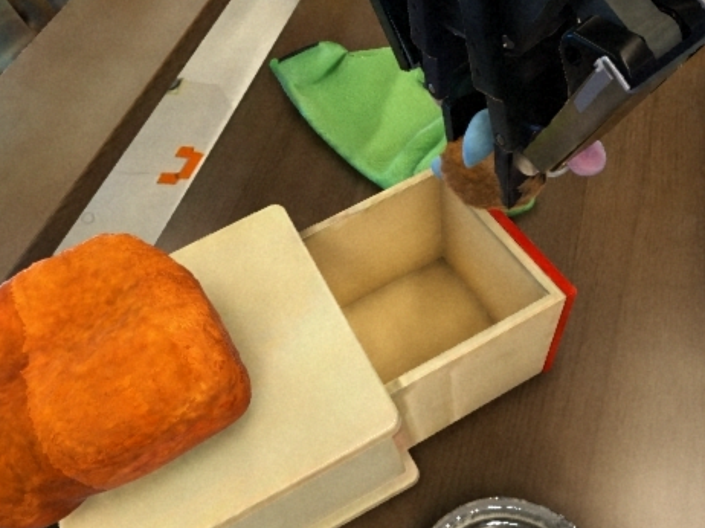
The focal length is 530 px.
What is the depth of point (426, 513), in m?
0.30
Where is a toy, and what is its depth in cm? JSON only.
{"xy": [475, 157], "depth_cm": 20.7}
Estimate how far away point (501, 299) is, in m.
0.32
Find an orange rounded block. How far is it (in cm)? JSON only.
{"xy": [58, 360], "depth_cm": 19.6}
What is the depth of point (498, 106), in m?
0.18
